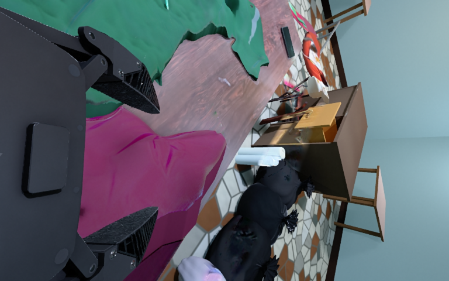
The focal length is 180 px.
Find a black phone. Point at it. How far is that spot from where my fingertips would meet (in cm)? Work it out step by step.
Where the fingertips would meet: at (163, 158), depth ≈ 19.8 cm
Black phone: at (285, 38), depth ≈ 86.9 cm
Ahead = object depth - fingertip depth = 86.9 - 19.8 = 67.1 cm
Right of the fingertips ≈ 37.1 cm
Down from the fingertips ≈ -52.2 cm
Distance = √(ahead² + right² + down²) = √(67.1² + 37.1² + (-52.2)²) = 92.8 cm
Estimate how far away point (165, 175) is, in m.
0.362
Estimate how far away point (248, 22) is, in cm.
65.5
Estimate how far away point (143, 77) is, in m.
0.144
